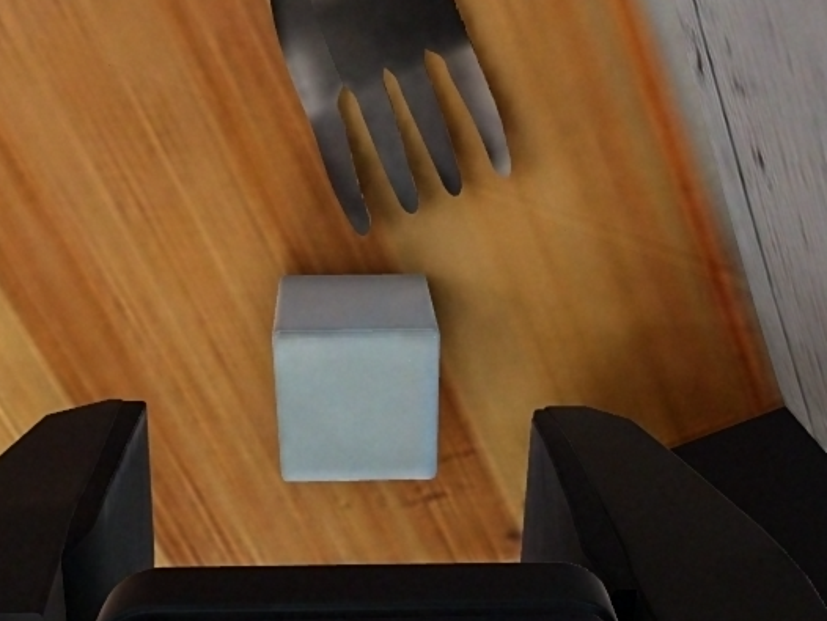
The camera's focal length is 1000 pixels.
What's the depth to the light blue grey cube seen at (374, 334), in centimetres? Estimated at 14.0 centimetres.
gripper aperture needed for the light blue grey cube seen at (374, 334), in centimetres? Looks like 2.3 centimetres.
